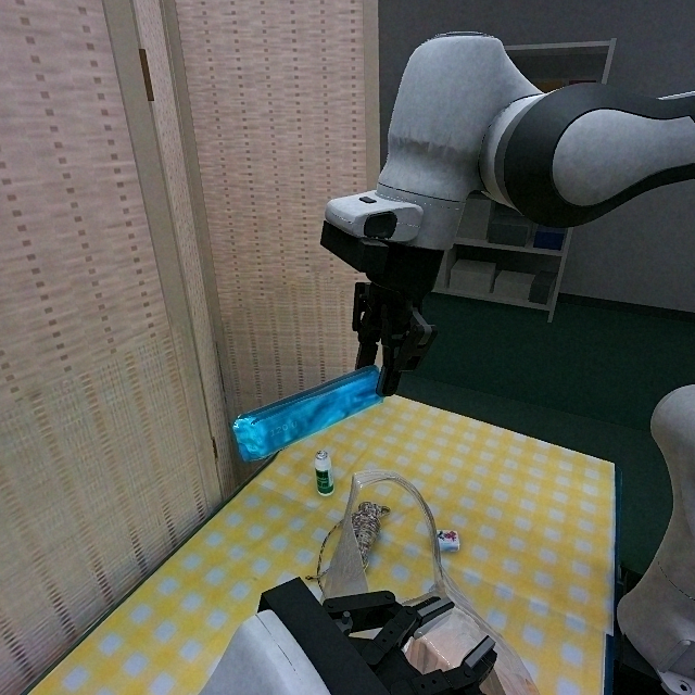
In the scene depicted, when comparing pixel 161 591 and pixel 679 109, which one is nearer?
pixel 679 109

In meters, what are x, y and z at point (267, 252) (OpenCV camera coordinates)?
(-0.208, -0.248, 1.191)

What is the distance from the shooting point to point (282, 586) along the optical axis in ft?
0.83

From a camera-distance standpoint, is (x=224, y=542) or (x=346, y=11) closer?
(x=224, y=542)

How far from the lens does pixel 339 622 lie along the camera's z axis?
326 millimetres

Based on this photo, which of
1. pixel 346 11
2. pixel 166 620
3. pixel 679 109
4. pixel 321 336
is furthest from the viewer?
pixel 321 336

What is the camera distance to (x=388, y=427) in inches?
45.51

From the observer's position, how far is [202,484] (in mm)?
882

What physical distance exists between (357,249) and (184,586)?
2.200ft

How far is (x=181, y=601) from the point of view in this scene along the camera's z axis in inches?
29.34

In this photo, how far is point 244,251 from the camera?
1.20m

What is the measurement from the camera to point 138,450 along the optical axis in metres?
0.74

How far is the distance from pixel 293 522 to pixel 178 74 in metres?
1.00

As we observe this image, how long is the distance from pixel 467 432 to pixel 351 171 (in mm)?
699

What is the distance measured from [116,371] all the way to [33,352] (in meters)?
0.12

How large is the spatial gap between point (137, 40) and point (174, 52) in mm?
531

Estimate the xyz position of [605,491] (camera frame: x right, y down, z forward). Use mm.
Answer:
(544, 304, 964)

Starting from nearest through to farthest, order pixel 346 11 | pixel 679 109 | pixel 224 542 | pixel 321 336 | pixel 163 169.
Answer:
pixel 679 109, pixel 163 169, pixel 224 542, pixel 346 11, pixel 321 336

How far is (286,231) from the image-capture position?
1165 millimetres

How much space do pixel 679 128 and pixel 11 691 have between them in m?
1.04

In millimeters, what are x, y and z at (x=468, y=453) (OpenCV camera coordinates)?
(283, 248, 1069)

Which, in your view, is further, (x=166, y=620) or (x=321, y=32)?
(x=321, y=32)

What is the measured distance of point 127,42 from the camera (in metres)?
0.56
